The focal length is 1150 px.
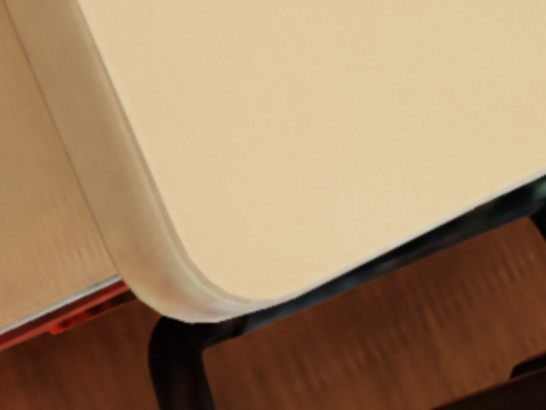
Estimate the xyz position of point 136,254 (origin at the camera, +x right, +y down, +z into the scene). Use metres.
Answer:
(-0.010, 0.004, 0.087)

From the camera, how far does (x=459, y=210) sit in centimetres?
9.9

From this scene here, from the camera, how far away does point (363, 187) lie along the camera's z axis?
0.094m

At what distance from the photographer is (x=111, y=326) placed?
0.193 metres

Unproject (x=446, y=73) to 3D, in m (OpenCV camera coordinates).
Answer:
(0.016, -0.012, 0.103)

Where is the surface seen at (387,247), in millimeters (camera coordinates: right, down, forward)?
(9, 3, 94)

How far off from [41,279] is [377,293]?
119 mm

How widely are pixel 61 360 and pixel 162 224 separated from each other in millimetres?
109

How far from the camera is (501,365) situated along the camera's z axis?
241 millimetres

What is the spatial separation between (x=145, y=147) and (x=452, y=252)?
16.5 cm

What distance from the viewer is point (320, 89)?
9.4cm

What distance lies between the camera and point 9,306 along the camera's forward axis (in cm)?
12.5

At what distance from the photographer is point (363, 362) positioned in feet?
0.724

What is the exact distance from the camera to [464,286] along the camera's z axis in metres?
0.241

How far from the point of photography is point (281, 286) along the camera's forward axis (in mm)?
87
